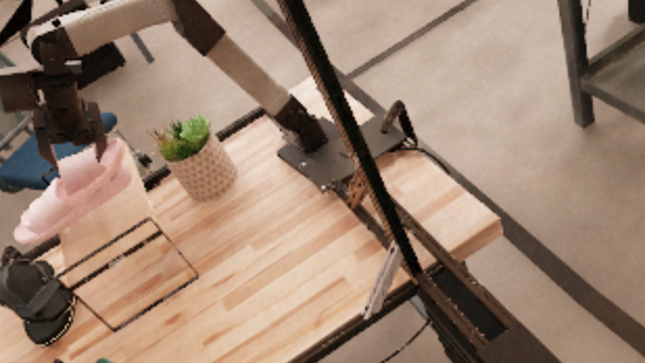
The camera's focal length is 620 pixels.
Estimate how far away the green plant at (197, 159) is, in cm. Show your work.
Physical size ≈ 18.4 cm
Endpoints: (176, 125), (219, 195)
Apparent size = √((219 - 176)² + (195 - 125)²) = 82 px
Distance = focal length × physical size / apparent size = 620 × 18.4 / 82 = 139.1 cm
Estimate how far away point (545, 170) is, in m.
2.242
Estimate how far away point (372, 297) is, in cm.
103.1
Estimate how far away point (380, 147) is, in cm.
128.8
